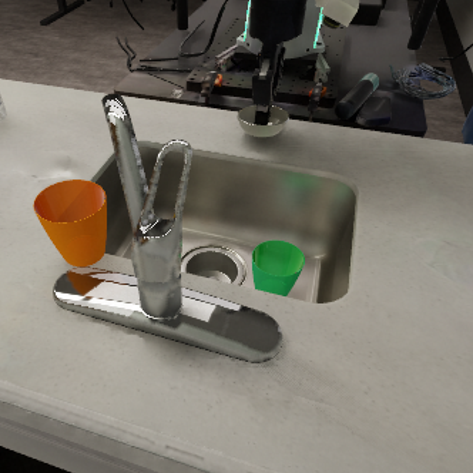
Query: The orange cup at (63, 214) — depth? (in centimetres)
Result: The camera is 46.7 cm from the orange cup at (63, 214).
Query: What's the depth of the faucet at (154, 307) in this frame? (in centimetres)
Result: It's about 37.9 cm away.
Query: Before the grasp: does the orange cup at (63, 214) fit within a 14 cm grip aperture? Reply YES or NO.
Result: YES
Query: How far off is the green cup at (279, 268) from the faucet at (154, 307)? (in centimetres)
Result: roughly 32.1 cm
